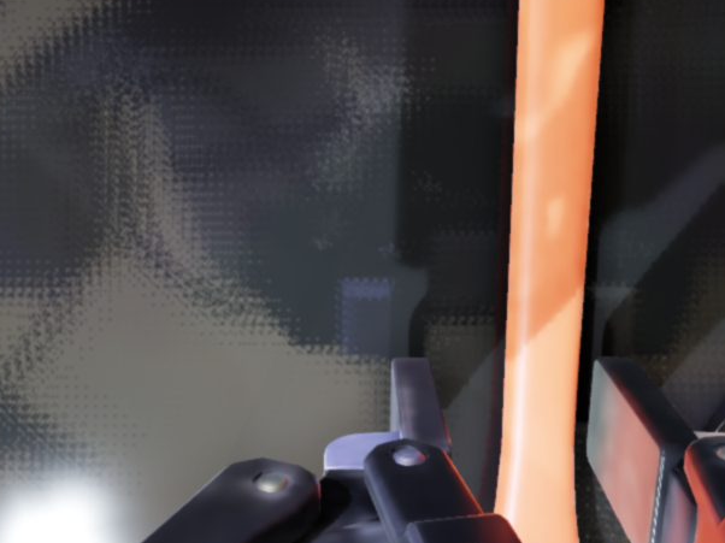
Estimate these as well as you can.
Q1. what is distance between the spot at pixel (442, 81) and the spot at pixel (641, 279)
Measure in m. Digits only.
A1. 0.053

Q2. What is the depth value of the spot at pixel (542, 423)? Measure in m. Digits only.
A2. 0.167

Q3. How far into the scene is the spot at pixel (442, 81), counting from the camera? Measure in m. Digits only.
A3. 0.161

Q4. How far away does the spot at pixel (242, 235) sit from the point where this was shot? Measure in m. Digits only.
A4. 0.170

